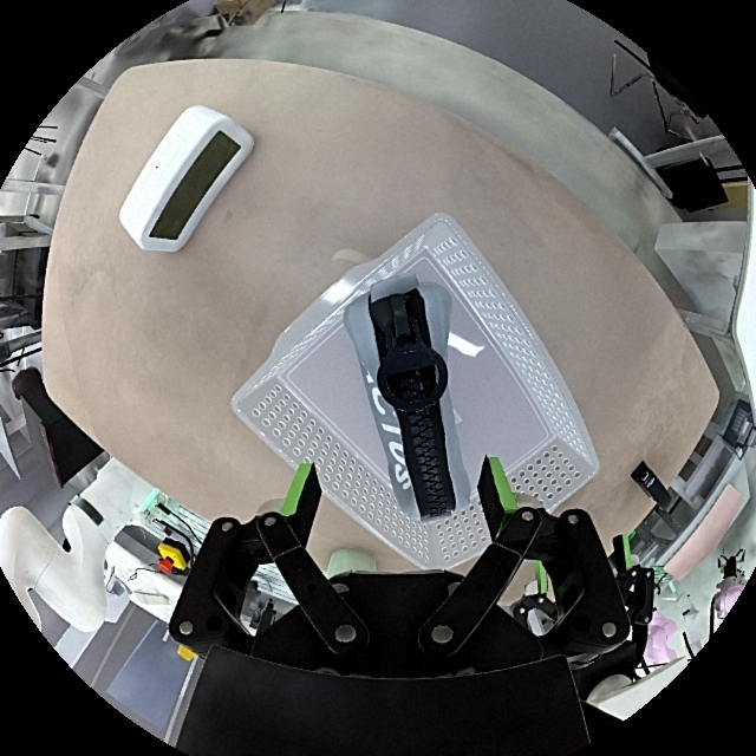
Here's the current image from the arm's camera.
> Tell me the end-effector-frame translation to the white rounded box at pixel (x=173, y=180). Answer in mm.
181 left, 192 up, 63 forward
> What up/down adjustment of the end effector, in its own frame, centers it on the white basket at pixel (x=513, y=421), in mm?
50 down
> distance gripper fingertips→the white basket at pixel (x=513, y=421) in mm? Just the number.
191
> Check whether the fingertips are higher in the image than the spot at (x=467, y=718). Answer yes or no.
Yes.
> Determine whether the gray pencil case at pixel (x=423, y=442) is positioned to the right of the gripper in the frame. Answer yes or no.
Yes.
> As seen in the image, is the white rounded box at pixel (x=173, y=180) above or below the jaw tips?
Above.
